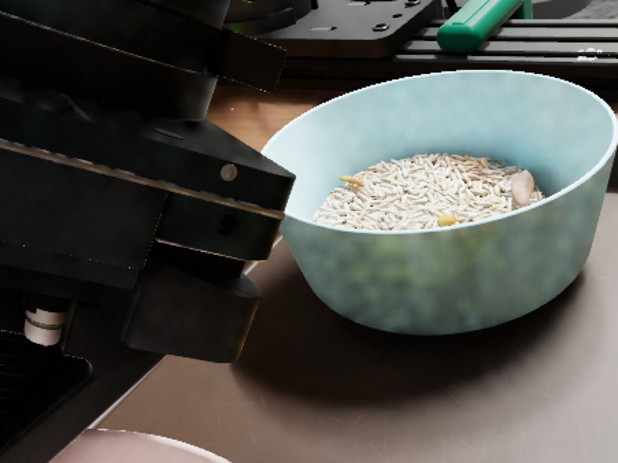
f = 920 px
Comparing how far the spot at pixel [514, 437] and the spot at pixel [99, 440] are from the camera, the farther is the spot at pixel [514, 437].
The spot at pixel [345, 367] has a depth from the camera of 28.8 cm.
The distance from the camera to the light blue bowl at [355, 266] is 27.3 cm.
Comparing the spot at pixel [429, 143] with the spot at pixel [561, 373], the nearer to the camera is the spot at pixel [561, 373].
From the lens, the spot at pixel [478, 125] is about 35.5 cm away.
